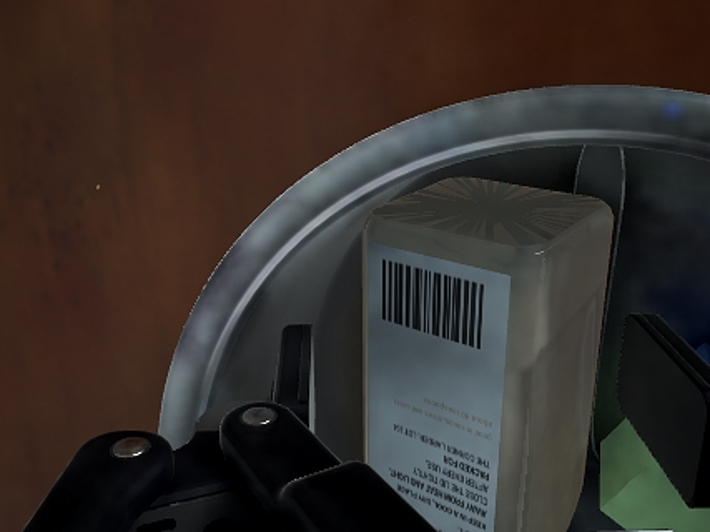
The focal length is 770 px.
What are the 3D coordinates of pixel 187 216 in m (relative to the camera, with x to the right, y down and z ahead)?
(-0.050, -0.015, 0.230)

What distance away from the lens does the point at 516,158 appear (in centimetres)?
19.2

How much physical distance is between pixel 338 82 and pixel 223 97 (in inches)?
1.34

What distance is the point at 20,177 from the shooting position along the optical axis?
0.242m

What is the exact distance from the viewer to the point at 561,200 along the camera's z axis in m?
0.172

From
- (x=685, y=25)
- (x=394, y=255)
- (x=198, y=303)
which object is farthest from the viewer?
(x=685, y=25)

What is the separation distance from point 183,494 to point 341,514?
0.102 feet

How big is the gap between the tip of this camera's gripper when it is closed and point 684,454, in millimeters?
50

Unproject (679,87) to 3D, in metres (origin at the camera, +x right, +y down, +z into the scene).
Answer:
(0.078, -0.043, 0.187)

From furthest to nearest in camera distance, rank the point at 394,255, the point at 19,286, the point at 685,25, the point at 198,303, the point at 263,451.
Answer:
the point at 19,286, the point at 685,25, the point at 394,255, the point at 198,303, the point at 263,451

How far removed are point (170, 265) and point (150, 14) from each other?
7.3 cm

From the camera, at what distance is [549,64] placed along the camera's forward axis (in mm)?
193

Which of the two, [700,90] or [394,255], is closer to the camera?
[394,255]

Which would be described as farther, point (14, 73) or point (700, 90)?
point (14, 73)

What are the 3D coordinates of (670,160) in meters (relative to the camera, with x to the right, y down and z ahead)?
(0.073, -0.024, 0.182)

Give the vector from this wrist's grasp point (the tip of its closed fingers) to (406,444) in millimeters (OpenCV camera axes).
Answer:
(-12, 22, 3)

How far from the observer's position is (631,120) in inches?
4.46

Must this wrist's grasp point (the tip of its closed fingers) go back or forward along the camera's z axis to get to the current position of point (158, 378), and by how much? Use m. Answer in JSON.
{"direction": "forward", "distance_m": 0.077}

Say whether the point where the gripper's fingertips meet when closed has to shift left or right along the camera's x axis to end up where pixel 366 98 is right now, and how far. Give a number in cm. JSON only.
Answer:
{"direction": "left", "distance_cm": 2.0}

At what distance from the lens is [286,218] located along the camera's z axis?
0.131m

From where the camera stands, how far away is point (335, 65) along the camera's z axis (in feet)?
0.680

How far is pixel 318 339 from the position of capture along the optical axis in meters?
0.208

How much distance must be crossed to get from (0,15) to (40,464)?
0.495ft

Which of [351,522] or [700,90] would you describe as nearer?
[351,522]

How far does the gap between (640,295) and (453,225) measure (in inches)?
2.71

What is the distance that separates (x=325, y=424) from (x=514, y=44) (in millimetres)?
112

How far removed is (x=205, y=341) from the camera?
142mm
